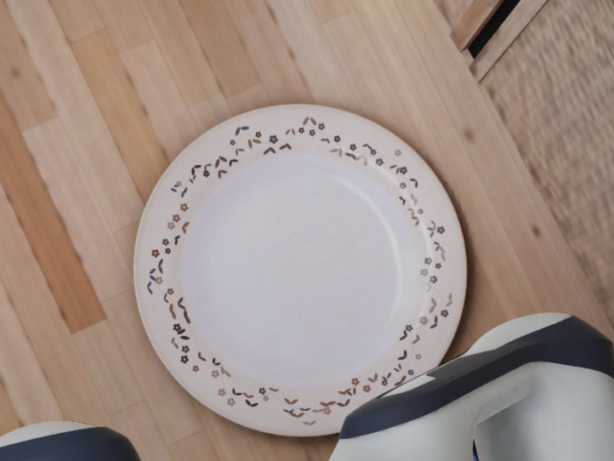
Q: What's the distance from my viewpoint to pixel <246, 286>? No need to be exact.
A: Approx. 6 feet
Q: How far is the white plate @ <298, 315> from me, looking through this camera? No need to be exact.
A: Approx. 6 feet
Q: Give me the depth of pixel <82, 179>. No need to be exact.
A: Approx. 6 feet
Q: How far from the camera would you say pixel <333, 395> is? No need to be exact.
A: Approx. 6 feet
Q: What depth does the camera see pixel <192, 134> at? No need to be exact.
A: Approx. 6 feet
